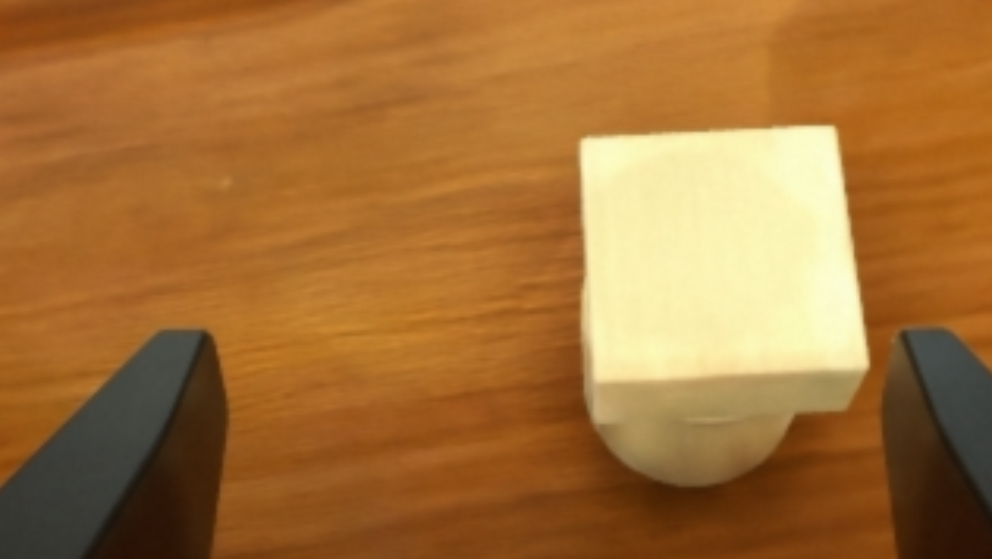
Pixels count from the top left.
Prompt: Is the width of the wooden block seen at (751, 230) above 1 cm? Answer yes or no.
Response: Yes.

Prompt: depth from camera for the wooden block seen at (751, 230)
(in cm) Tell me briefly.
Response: Roughly 15.7 cm from the viewpoint.

